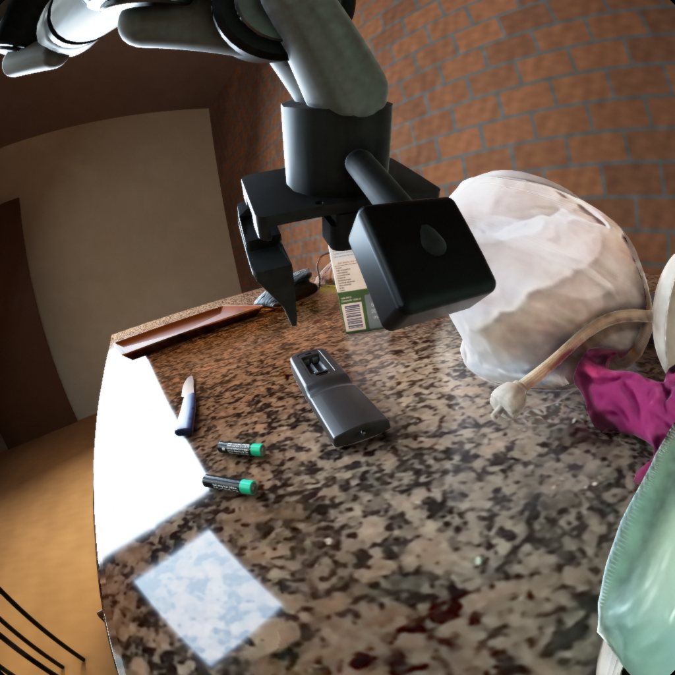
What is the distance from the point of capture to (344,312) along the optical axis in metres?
0.528

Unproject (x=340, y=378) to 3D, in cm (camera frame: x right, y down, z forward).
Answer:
(0.3, 4.1, 32.7)

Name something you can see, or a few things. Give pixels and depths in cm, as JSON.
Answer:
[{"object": "blue handled knife", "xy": [188, 411], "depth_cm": 33.2}, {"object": "thin beige rod", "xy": [506, 397], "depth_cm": 19.7}, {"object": "brown tray", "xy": [224, 314], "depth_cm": 98.7}, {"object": "dark bag", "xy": [300, 283], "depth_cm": 102.2}]

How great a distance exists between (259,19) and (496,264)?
8.51 inches

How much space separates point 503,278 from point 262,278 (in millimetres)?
176

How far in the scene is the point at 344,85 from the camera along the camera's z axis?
104mm

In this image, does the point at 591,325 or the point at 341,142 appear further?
the point at 591,325

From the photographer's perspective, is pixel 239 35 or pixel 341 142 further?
pixel 341 142

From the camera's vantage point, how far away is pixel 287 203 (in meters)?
0.147

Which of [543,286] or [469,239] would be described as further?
[543,286]

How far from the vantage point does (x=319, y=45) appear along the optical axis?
0.085 m

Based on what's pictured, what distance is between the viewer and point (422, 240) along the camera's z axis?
10.3 centimetres

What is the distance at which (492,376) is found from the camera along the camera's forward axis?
0.277 m

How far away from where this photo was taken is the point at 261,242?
0.169m

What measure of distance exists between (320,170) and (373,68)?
5.4 centimetres

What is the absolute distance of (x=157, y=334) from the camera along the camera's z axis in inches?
35.37

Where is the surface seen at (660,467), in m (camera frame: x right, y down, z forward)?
(0.132, 0.053, 0.079)

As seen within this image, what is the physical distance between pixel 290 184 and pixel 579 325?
0.801 feet
